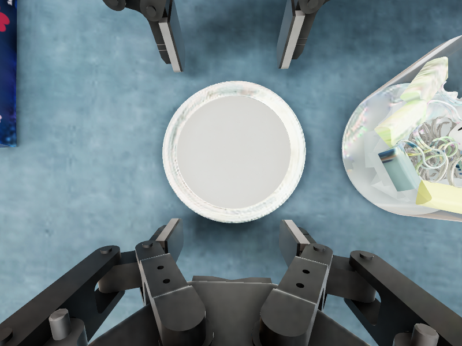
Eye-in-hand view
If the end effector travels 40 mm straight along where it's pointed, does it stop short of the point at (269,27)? Yes.
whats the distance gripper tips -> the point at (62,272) 14 cm from the fingertips.
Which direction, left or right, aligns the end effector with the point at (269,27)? Right, that's it.
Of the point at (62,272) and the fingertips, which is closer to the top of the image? The fingertips are closer to the top edge than the point at (62,272).
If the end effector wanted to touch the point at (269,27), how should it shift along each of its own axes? The gripper should go 3 cm right, 15 cm up and 6 cm forward.
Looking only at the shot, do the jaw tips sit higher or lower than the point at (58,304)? The jaw tips are higher in the shot.
